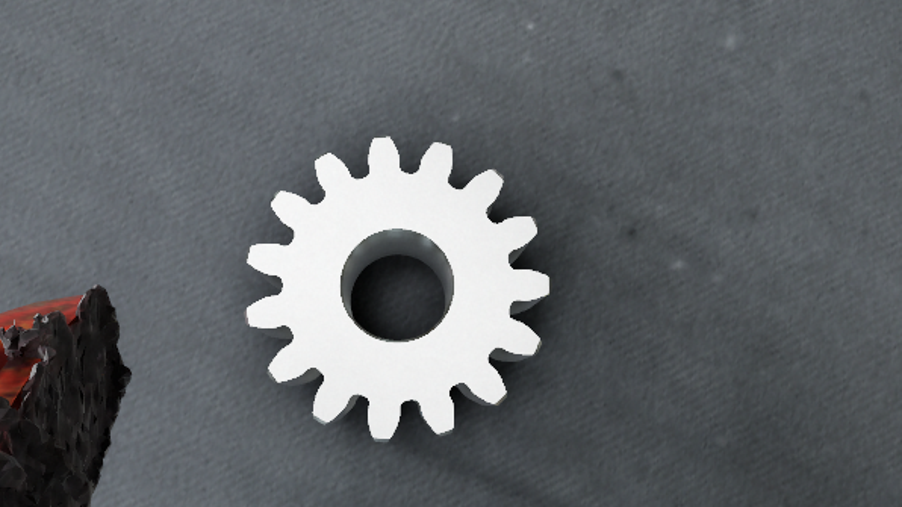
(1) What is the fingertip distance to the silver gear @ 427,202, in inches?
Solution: 2.6
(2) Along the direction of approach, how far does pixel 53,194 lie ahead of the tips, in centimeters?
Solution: 8.9
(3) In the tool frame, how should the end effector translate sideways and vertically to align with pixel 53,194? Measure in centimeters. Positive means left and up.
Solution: [6.8, -1.4]
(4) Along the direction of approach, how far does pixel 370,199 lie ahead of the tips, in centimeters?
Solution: 6.5
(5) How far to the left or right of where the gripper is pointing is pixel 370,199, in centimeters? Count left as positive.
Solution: 1.6
